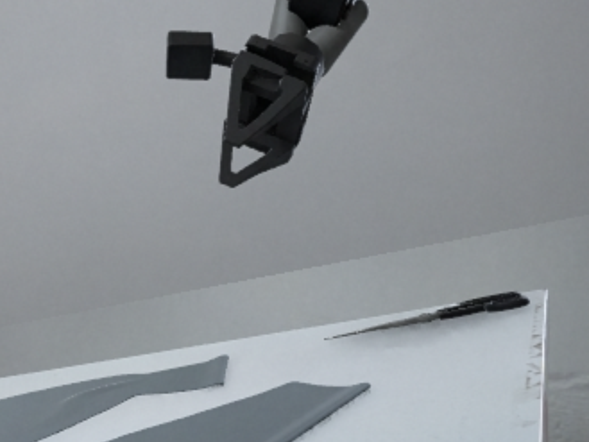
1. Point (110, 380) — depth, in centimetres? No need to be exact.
102cm.
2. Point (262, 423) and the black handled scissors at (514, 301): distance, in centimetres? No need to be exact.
38cm.
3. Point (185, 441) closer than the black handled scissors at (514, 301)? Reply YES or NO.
YES.
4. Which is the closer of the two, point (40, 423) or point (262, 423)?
Point (262, 423).
